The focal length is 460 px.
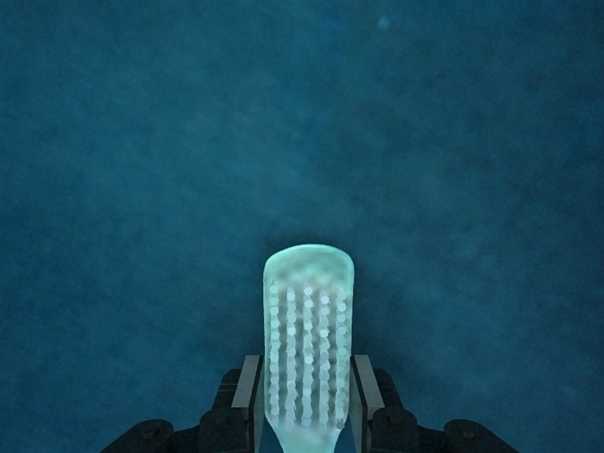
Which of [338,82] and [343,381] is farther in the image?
[338,82]

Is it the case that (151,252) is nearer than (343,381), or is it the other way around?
(343,381)

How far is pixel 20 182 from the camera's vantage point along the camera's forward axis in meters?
0.188

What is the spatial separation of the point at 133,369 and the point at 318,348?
3.60 inches

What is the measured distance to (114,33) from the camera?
0.584 feet

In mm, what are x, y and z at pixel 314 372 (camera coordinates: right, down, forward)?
(4, 53, 165)

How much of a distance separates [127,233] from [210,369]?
0.070m

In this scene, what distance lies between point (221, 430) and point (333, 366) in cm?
5.5

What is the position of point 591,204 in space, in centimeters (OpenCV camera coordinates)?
(11.9, -0.9, 18.9)

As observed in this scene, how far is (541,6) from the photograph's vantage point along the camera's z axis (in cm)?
17.5

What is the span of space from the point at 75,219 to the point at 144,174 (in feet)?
0.115

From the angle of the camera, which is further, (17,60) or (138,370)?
(138,370)

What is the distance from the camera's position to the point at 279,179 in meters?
0.187

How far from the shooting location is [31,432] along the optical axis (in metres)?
0.208

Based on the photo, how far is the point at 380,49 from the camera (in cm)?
17.8

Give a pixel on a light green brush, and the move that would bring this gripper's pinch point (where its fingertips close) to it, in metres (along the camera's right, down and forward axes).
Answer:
(319, 365), offset (0.005, -0.008, 0.000)

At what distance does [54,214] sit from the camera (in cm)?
19.0

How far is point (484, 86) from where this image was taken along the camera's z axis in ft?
0.593
